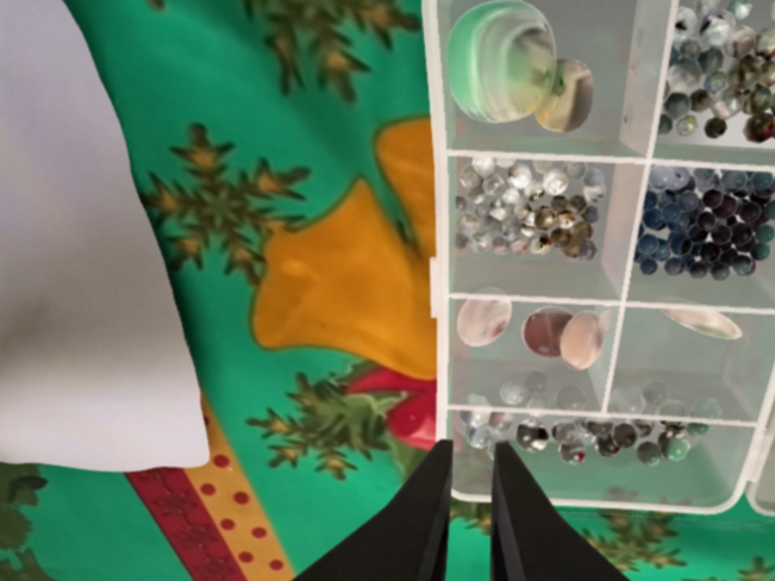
From the fingertips, the distance to the peach oval bead located at (580,347) comes to 5 cm.
The distance between the lens and the spot at pixel (289,54) is 13 cm.
Compared with the fingertips, the spot at pixel (667,172) sits off to the side by 4 cm right.
The side-to-side move that centers the gripper on the spot at pixel (289,54) is 5 cm left.
The along-axis distance from the fingertips to the spot at pixel (667,172) works out to 4 cm.
